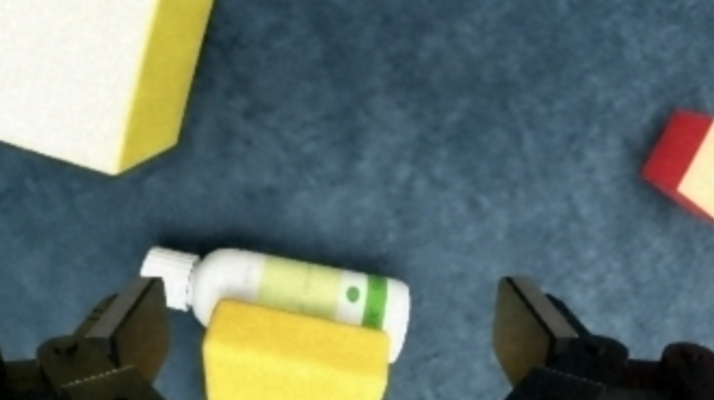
Q: Find: distance between gripper tips and the surface at 702,189. Report lengths in centimetres. Round it. Leave out the unit.
A: 18
Q: Find: distance between gripper tips and the cube at 704,187. Report lengths in centimetres. Round it. Leave out the unit.
A: 18
Q: Find: distance between gripper tips and the yellow cube at 61,65. Report lengths in centimetres. Round it. Leave out the unit.
A: 12
Q: Find: distance between gripper tips and the surface at 494,57. Report lengths in centimetres. Round it. Leave out the unit.
A: 14
Q: Find: distance between gripper tips and the surface at 386,89. Report lengths in centimetres. Round it. Leave out the unit.
A: 12
